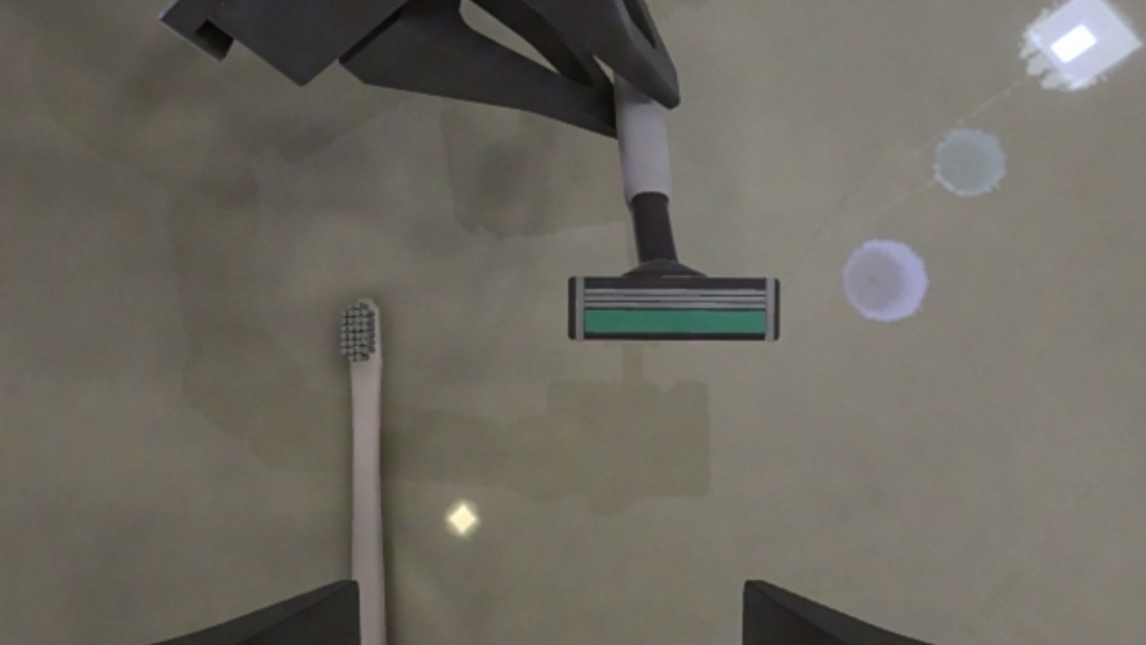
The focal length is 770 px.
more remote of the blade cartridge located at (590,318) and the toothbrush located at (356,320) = toothbrush
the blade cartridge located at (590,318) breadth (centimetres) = 1.1
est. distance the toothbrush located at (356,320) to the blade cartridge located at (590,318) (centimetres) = 14.4
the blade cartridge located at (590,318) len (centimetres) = 3.8
